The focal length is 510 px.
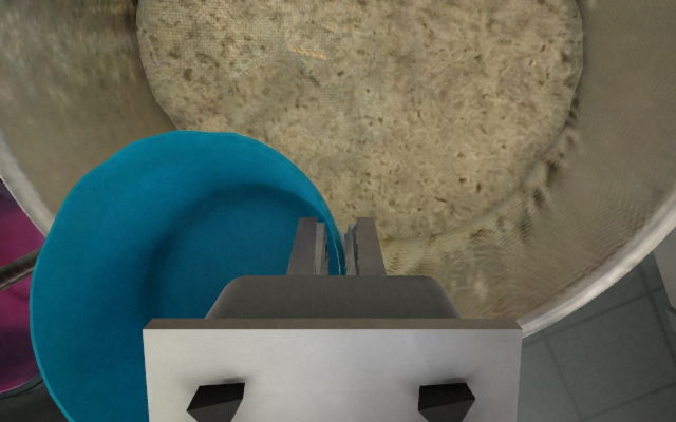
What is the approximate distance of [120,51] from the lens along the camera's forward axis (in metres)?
0.355

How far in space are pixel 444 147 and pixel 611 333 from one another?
0.715 metres

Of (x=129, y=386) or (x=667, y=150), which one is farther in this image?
(x=667, y=150)

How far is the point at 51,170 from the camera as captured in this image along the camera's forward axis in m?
0.246

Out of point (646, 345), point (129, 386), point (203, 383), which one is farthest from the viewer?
point (646, 345)

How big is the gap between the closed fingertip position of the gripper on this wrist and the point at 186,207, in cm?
7.1

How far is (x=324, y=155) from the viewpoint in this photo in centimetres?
40.9

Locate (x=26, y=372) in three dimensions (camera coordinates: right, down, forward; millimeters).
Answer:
(-437, 228, 720)

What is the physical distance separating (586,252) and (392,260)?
14.1cm

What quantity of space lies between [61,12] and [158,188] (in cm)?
18.7

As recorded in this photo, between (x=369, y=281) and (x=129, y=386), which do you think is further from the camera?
(x=129, y=386)

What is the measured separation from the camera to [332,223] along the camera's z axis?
0.415ft

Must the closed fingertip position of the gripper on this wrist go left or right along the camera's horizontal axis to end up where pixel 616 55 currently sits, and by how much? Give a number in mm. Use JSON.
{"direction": "right", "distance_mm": 169}

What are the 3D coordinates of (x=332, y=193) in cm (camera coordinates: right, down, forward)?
(-0.5, -1.4, 41.3)

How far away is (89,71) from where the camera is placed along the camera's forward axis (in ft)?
1.017

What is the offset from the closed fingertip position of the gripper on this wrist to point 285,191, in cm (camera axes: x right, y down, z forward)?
(-1.7, -1.5, 4.0)

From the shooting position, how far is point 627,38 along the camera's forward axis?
0.299m

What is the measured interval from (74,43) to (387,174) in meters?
0.228

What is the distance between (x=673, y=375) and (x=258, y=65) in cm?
96.2

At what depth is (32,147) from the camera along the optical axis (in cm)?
24.0

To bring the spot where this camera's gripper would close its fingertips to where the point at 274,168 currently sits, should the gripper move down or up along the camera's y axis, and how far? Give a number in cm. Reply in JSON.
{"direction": "up", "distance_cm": 2.1}

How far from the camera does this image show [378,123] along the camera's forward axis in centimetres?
39.5

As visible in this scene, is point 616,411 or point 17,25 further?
point 616,411

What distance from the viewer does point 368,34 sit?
381 millimetres

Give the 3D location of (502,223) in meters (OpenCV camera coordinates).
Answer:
(0.110, 0.008, 0.344)

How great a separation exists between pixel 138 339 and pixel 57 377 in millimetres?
36

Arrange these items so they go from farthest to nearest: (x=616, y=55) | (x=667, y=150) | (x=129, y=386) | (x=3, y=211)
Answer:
1. (x=3, y=211)
2. (x=616, y=55)
3. (x=667, y=150)
4. (x=129, y=386)
